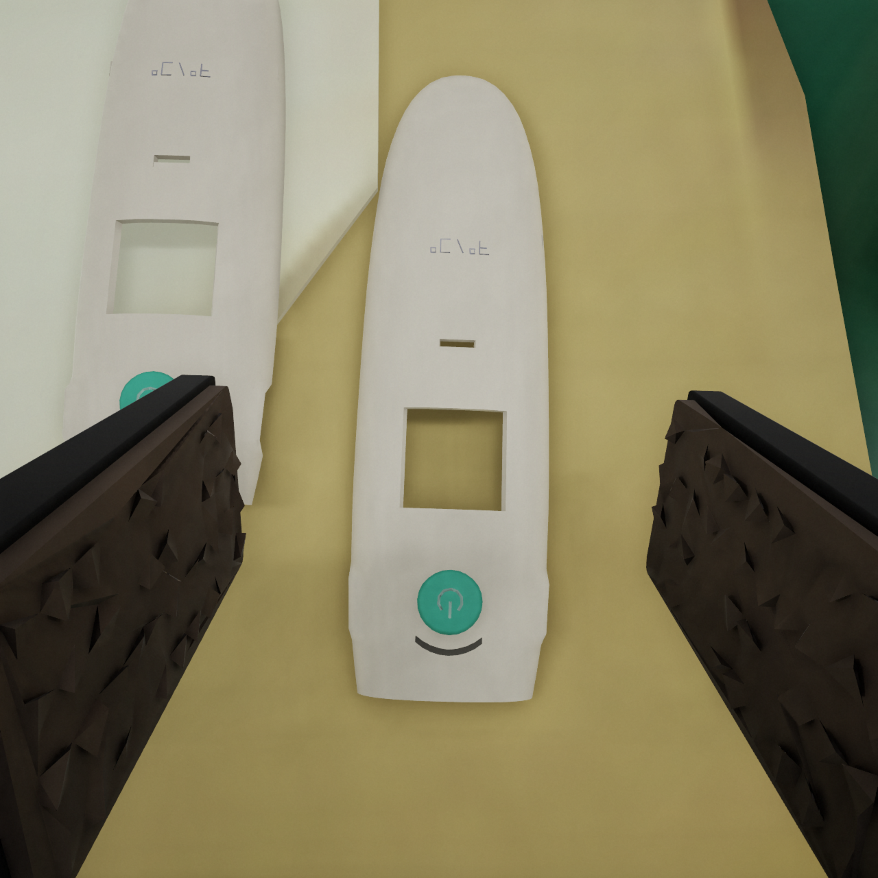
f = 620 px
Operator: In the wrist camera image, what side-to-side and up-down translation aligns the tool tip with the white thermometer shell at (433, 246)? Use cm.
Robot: 0.2 centimeters to the left, 2.6 centimeters up
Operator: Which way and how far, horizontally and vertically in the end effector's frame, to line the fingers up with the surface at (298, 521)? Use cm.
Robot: 3.0 centimeters to the left, 2.7 centimeters down
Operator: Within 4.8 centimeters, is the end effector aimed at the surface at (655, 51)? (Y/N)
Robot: N
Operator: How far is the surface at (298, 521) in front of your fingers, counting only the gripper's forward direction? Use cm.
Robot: approximately 4.0 centimeters
